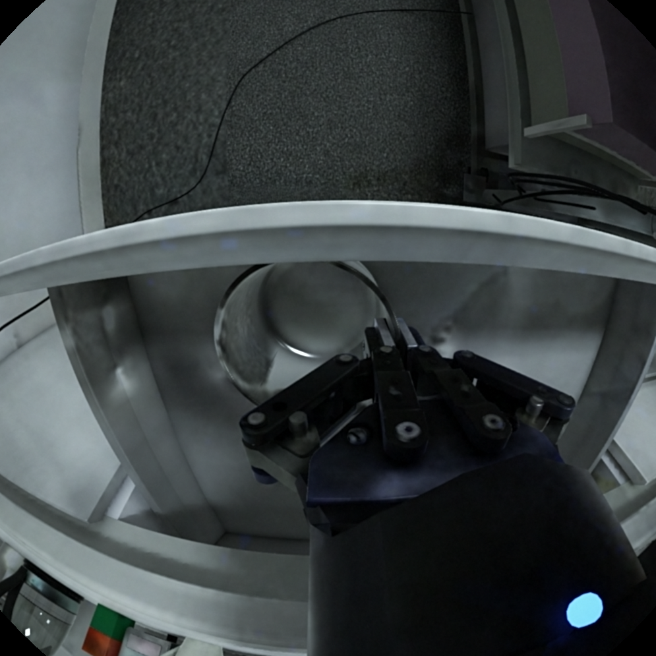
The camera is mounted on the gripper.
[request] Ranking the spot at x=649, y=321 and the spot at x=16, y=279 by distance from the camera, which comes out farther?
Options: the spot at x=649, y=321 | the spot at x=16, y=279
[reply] the spot at x=649, y=321
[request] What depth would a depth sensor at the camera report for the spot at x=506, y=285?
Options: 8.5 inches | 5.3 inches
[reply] 8.5 inches
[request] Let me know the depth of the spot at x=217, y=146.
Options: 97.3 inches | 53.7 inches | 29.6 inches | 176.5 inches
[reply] 29.6 inches
